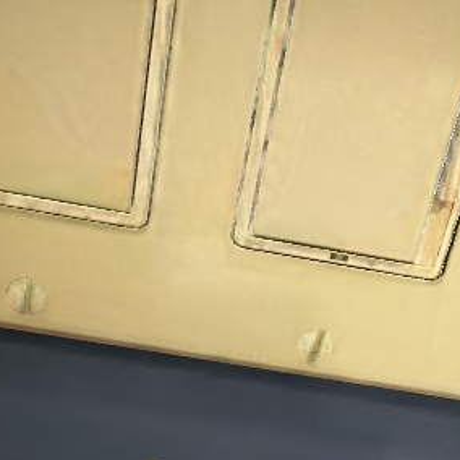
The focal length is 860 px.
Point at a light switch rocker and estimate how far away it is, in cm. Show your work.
Position in the image: (413, 57)
Endpoints: (277, 99), (453, 133)
Size in pixels = sqrt((453 - 277)**2 + (133 - 99)**2) = 179 px
Real size ~ 2.5 cm
Depth = focal length * real size / size in pixels = 860 * 2.5 / 179 = 12.0 cm
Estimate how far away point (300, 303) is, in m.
0.136
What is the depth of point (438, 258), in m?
0.132
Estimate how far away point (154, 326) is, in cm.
13.7
